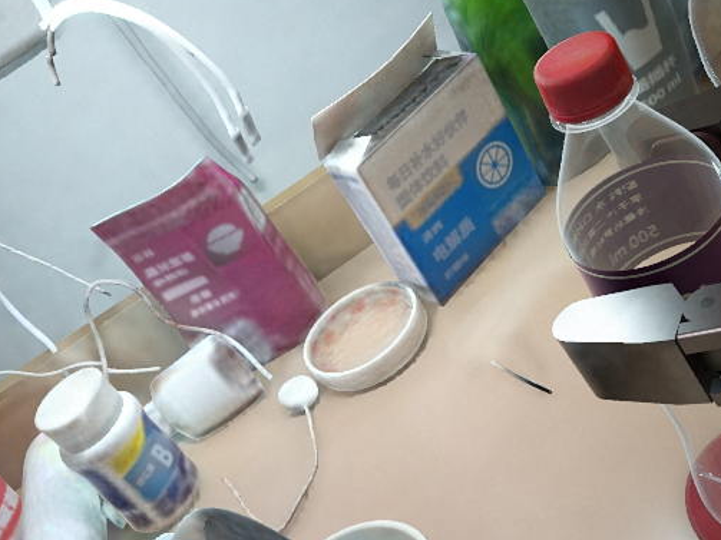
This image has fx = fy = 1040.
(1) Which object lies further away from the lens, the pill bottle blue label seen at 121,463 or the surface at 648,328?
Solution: The pill bottle blue label seen at 121,463
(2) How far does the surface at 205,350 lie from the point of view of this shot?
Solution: 0.770 m
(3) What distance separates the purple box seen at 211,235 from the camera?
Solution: 0.749 m
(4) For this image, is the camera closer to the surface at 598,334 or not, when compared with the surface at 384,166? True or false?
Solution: True
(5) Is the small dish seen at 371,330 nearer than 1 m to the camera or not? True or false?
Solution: True
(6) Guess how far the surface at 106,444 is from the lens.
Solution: 0.680 m
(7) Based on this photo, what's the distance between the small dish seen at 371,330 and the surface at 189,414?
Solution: 0.149 m
